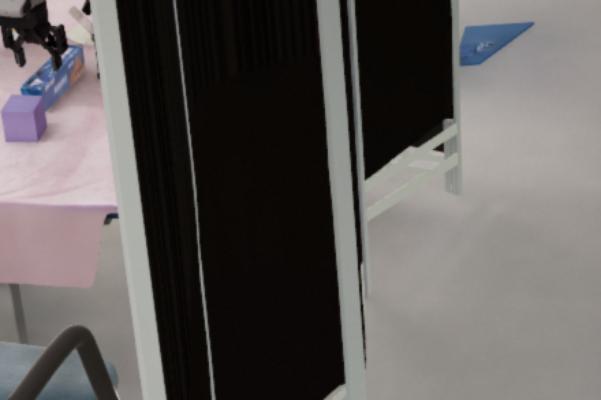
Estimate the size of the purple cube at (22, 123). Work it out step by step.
Physical span ≈ 9.5 cm
Edges: (22, 141), (24, 95)
Span in the image = √((24 − 22)² + (141 − 95)²) = 46 px
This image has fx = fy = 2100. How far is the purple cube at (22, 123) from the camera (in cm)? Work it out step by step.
Distance from the camera = focal length × physical span / span in the image = 2100 × 9.5 / 46 = 433.7 cm
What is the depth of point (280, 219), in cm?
416.8
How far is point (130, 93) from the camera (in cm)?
322.3
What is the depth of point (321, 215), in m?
4.295
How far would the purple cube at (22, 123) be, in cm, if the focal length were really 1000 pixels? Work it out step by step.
Distance from the camera = focal length × physical span / span in the image = 1000 × 9.5 / 46 = 206.5 cm
